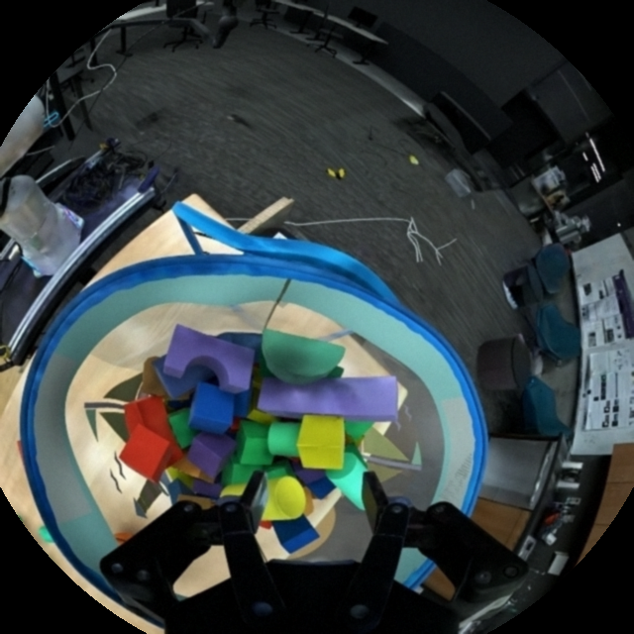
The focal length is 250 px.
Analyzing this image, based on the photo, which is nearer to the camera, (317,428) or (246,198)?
(317,428)

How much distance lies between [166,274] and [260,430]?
0.623 feet

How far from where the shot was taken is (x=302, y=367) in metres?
0.205

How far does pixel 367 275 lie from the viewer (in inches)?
5.64

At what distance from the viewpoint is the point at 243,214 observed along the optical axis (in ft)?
4.856

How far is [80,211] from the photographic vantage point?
377mm

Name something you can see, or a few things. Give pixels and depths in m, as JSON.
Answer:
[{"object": "green half round block", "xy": [303, 356], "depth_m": 0.210}, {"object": "long purple brick", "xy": [369, 402], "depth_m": 0.195}, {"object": "yellow cube", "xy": [316, 443], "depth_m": 0.181}, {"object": "light brown slab", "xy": [271, 214], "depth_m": 0.873}, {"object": "purple arch", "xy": [186, 350], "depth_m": 0.176}]

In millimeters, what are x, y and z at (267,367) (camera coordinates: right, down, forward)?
(-46, 47, 228)

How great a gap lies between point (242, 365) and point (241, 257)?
0.105 meters

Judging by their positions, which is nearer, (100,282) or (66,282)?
(100,282)

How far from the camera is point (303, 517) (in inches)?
7.58

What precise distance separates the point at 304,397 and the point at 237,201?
161.3 centimetres

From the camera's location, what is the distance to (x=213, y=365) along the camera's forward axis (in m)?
0.204

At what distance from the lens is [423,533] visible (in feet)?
0.231

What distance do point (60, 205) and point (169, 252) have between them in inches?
17.73

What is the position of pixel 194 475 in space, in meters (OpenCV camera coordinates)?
(-0.129, 0.167, 0.203)

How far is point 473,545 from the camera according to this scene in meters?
0.048

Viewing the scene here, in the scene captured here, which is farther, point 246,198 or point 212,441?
point 246,198
